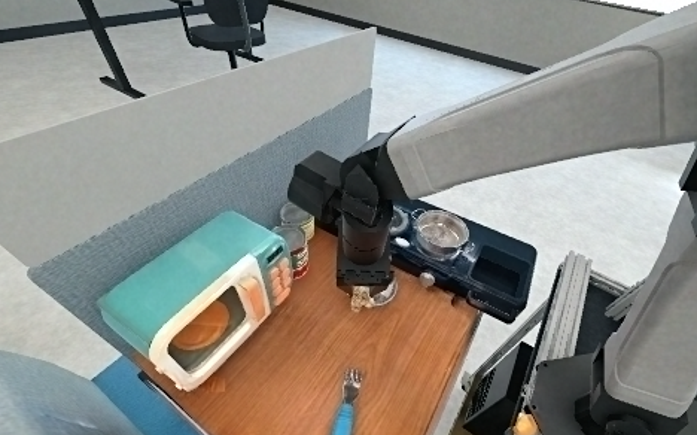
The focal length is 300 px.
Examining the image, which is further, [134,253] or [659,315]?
[134,253]

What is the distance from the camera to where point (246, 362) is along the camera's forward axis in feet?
1.437

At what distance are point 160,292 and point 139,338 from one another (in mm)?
52

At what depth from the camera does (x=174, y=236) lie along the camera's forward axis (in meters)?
0.438

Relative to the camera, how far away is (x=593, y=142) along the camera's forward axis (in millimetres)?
174

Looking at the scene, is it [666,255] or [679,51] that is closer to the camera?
[679,51]

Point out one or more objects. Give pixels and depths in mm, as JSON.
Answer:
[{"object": "fork", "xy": [349, 398], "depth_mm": 399}, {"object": "silver pot", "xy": [450, 230], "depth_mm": 594}]

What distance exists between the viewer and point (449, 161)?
230mm

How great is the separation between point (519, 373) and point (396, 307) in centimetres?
39.0

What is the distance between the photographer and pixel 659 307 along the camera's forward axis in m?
0.203

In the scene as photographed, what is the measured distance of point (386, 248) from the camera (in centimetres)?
42.0

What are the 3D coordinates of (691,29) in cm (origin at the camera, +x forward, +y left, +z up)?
(13.2, -15.2, 8.2)

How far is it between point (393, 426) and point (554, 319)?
304mm

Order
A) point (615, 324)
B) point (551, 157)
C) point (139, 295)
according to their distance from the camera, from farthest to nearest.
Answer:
point (615, 324) > point (139, 295) > point (551, 157)

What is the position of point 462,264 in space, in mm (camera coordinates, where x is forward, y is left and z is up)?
(542, -217, -91)

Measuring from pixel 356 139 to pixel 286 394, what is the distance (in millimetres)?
584

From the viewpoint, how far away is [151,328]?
320mm

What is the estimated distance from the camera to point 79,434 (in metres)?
0.367
